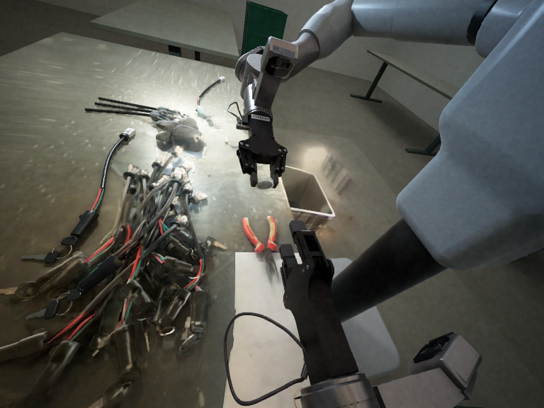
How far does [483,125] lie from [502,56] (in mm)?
83

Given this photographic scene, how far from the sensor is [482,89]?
0.908 feet

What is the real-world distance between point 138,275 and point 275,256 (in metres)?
0.24

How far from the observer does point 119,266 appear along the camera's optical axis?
0.30 meters

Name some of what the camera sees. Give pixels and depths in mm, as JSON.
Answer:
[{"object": "red handled pliers", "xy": [258, 246], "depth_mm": 409}]

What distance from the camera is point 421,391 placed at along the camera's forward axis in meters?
0.16

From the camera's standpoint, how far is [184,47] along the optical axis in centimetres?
130.5

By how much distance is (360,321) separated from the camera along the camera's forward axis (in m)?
0.86

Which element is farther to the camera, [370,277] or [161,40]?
[161,40]

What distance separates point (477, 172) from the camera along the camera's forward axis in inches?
11.54

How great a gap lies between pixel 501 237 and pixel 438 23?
38.3 centimetres

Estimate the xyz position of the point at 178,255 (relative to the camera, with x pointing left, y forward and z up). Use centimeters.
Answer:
(17.0, 37.0, -9.4)

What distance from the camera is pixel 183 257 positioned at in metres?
0.37

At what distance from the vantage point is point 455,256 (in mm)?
327

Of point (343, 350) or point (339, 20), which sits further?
point (339, 20)

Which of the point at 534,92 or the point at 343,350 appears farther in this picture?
the point at 534,92

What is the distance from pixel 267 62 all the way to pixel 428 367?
0.40 metres

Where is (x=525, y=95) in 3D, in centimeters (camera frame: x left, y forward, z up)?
(-29.9, 23.8, 12.7)
